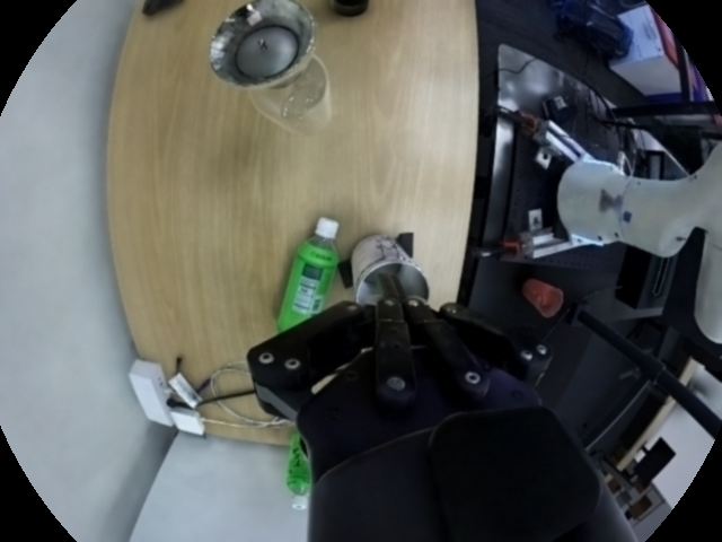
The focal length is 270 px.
Q: Do you need to move left to be aligned with the silver round disc at (272, 59)? Write 1 for yes and 0 for no.
A: 1
Q: Along the direction of approach, how far does the pinkish-orange cup at (539, 291) lie ahead of the tips?
A: about 9 inches
Q: If the gripper moves 10 inches in the direction it points, is it still short of the green tea bottle at (307, 302), or not? Write 1 for yes and 0 for no.
A: 0
Q: What is the projected distance from the fingertips to the silver round disc at (272, 59) along the approach direction?
A: about 2 inches
Q: Give me the range from the camera to the clear glass carafe at (309, 94).
A: about 9 inches
Q: Report the distance the surface at (295, 169) lies ahead of the fingertips along the gripper's heading.
A: about 11 inches
Q: If the end effector wanted to touch the surface at (352, 203), how should it shift along each of its own axes?
A: left: 1 inch; up: 0 inches; forward: 11 inches
